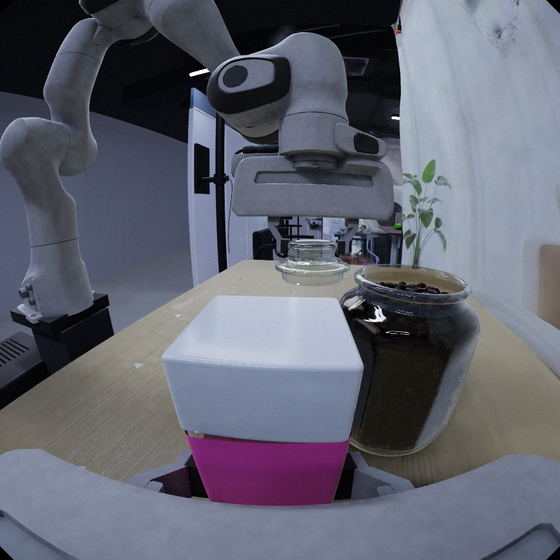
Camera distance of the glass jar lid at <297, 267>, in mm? 307 mm
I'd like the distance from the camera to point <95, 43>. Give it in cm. 27.8 cm
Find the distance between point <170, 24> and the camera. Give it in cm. 25.0 cm
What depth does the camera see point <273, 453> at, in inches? 2.9 in
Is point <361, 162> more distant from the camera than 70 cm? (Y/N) N
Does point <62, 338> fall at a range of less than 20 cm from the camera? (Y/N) N
